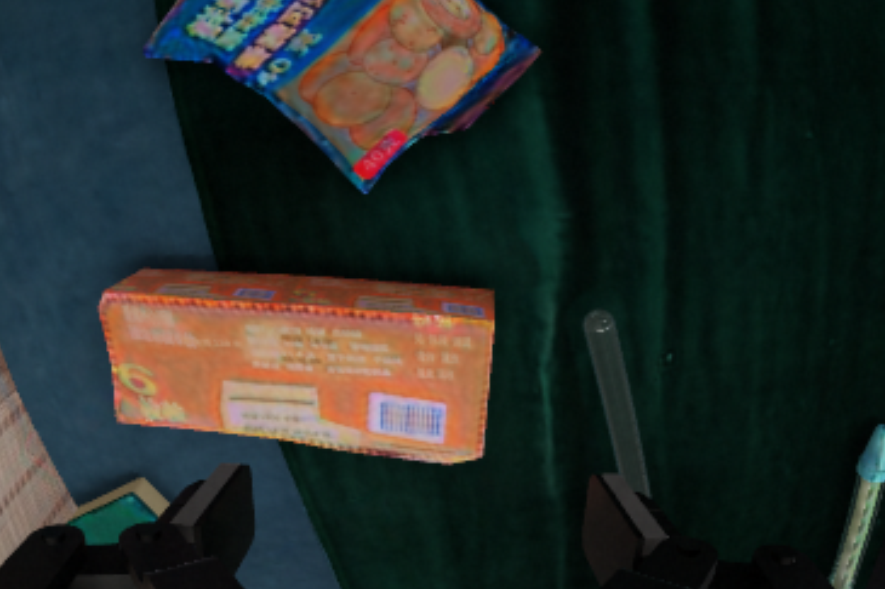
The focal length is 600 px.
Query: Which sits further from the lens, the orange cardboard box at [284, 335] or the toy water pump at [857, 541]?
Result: The toy water pump
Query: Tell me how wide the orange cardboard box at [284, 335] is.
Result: 0.094 metres
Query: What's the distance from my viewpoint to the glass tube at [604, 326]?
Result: 0.335 metres
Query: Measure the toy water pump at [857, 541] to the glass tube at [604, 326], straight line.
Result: 0.328 metres
